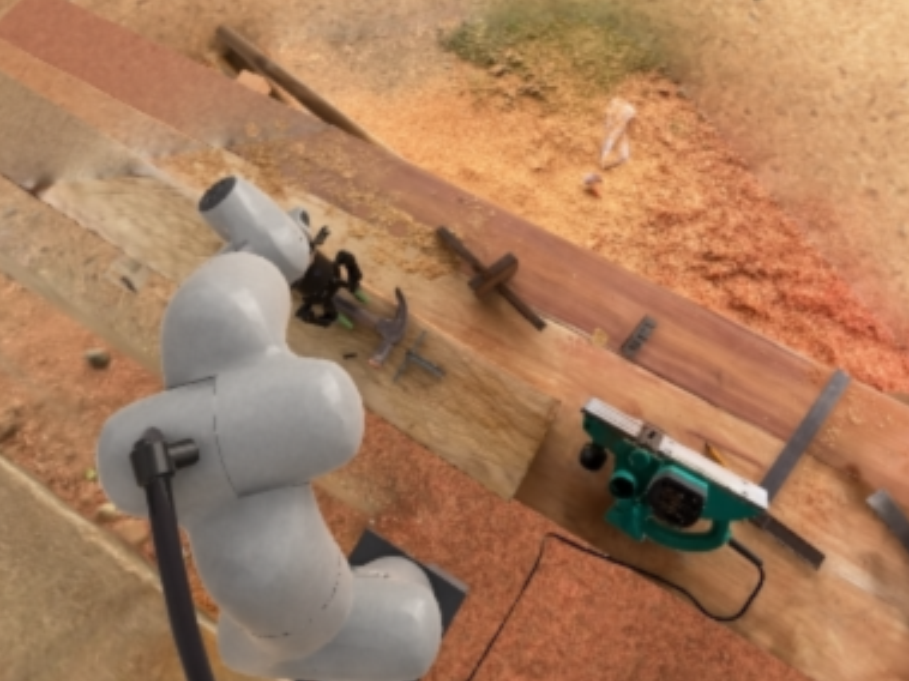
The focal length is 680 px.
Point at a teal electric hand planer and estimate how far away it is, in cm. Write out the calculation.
Pixel: (636, 480)
Edge pixels: (639, 541), (692, 450)
Apparent size = sqrt((692 - 639)**2 + (541 - 450)**2) = 105 px
True size ~ 16.9 cm
Depth = focal length * true size / apparent size = 680 * 16.9 / 105 = 109.4 cm
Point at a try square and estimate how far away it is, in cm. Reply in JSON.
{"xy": [773, 485], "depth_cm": 112.3}
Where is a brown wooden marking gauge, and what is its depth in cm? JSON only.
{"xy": [507, 264], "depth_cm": 124.2}
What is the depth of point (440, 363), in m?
1.186
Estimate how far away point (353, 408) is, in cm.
59.0
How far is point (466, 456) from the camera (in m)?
1.128
